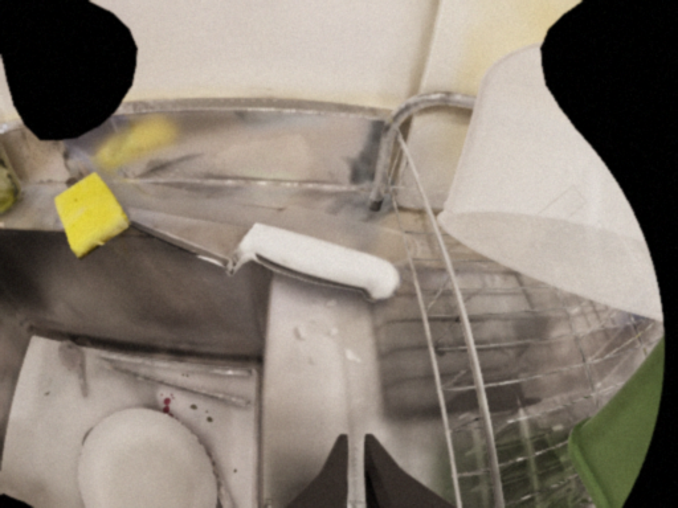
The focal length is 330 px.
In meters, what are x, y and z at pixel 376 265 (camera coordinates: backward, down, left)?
(-0.266, 0.009, -0.031)

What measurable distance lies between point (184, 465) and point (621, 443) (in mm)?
495

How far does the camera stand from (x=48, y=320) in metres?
0.44

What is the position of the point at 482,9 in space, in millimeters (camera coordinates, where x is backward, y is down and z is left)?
(-203, -205, -121)

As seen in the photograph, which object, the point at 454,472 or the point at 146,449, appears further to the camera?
the point at 146,449

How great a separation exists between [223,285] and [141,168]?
6.71 inches

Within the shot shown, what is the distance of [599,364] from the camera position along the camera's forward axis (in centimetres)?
26.0

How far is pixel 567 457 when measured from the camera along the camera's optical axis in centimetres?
19.8

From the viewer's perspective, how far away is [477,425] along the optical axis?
0.711 ft

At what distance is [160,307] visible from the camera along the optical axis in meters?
0.40

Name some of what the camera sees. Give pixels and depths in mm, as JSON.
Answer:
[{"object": "wire drying rack", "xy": [375, 207], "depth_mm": 348}, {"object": "white-handled knife", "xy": [366, 278], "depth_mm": 258}, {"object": "yellow sponge", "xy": [77, 211], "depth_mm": 267}]

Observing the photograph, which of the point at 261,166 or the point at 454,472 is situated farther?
the point at 261,166

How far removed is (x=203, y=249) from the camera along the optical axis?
27.6cm

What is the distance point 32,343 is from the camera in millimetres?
421

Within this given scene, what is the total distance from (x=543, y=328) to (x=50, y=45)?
0.36 meters

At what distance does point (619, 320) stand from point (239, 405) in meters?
0.55

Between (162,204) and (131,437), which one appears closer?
(162,204)

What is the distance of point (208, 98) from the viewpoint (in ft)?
0.93
